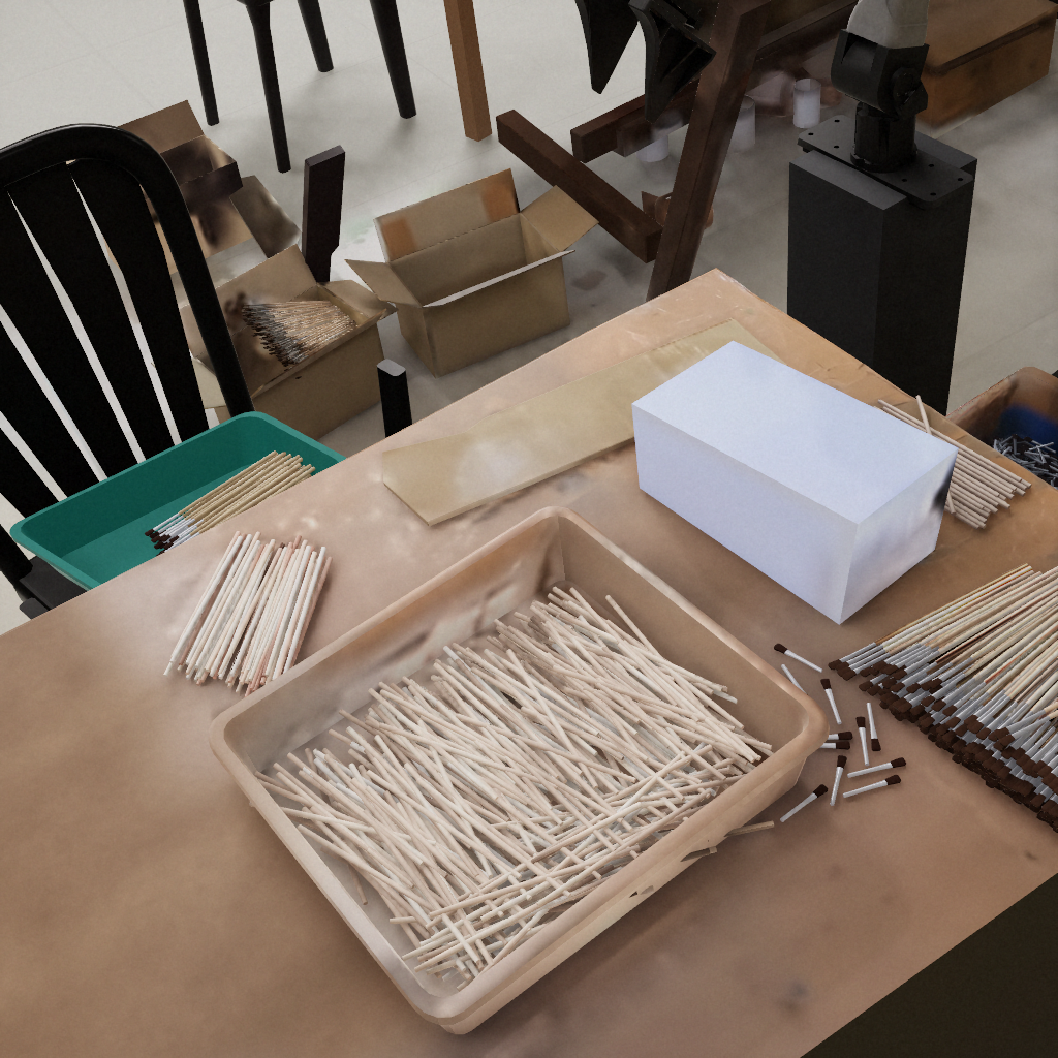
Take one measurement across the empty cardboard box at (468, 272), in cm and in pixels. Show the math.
Physical span ~ 40.7 cm
Opposite edges: (393, 303), (598, 221)
Span in pixels = sqrt((598 - 393)**2 + (303 - 221)**2) = 221 px
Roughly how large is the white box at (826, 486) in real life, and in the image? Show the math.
Physical span ~ 24.4 cm
Opposite edges: (670, 380), (926, 555)
Span in pixels = sqrt((926 - 670)**2 + (555 - 380)**2) = 310 px
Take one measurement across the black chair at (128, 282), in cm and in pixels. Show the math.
Physical span ~ 24.5 cm
Opposite edges: (15, 328), (203, 253)
Span in pixels = sqrt((203 - 15)**2 + (328 - 253)**2) = 202 px
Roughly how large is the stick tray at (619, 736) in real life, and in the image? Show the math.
Physical span ~ 32.4 cm
Opposite edges: (320, 889), (715, 622)
Span in pixels = sqrt((715 - 320)**2 + (889 - 622)**2) = 477 px
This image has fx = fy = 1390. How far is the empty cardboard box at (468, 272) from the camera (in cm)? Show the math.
Distance = focal length * physical span / span in pixels = 1390 * 40.7 / 221 = 256.0 cm
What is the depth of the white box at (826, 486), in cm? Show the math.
Distance = focal length * physical span / span in pixels = 1390 * 24.4 / 310 = 109.4 cm
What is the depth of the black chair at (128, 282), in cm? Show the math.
Distance = focal length * physical span / span in pixels = 1390 * 24.5 / 202 = 168.6 cm
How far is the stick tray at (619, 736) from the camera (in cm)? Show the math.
Distance = focal length * physical span / span in pixels = 1390 * 32.4 / 477 = 94.4 cm
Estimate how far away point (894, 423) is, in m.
1.05
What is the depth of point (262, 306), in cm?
241.4
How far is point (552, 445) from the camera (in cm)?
122.3
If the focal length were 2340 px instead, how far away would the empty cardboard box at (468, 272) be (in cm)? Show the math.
Distance = focal length * physical span / span in pixels = 2340 * 40.7 / 221 = 430.9 cm
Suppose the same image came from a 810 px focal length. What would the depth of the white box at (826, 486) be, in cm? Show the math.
Distance = focal length * physical span / span in pixels = 810 * 24.4 / 310 = 63.8 cm
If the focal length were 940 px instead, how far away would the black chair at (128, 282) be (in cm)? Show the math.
Distance = focal length * physical span / span in pixels = 940 * 24.5 / 202 = 114.0 cm
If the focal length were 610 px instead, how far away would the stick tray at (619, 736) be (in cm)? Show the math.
Distance = focal length * physical span / span in pixels = 610 * 32.4 / 477 = 41.4 cm
